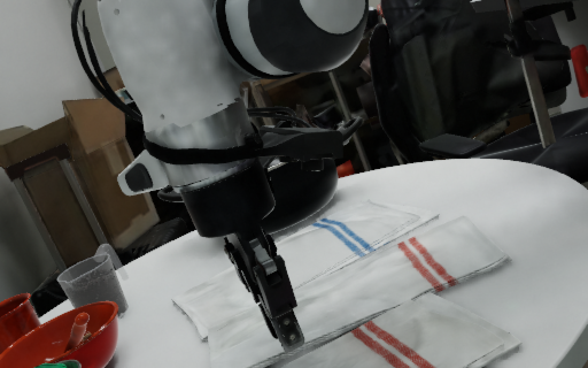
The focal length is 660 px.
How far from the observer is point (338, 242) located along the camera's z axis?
90.3 cm

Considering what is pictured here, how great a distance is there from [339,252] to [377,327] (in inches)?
9.24

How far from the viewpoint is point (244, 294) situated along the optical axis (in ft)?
2.790

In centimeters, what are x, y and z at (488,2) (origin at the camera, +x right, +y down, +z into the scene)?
(28.0, -26.0, 94.5)

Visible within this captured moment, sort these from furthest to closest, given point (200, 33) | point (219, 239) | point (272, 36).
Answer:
1. point (219, 239)
2. point (200, 33)
3. point (272, 36)

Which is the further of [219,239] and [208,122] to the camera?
[219,239]

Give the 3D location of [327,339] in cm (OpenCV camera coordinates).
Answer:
(3.4, 15.5, 65.5)

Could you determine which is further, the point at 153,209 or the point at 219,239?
the point at 153,209

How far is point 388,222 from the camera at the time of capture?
2.953 ft

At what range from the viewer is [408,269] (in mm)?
730

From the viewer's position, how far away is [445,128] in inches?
76.98

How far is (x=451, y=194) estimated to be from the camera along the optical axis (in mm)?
919

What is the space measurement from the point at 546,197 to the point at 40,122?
198.3 cm

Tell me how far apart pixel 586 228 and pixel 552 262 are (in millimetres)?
71

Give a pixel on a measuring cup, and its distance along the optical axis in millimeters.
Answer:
[79, 293], 929 millimeters

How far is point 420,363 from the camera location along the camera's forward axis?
1.804 ft

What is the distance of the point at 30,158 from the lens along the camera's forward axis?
1.645 m

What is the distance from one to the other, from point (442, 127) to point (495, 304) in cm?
135.3
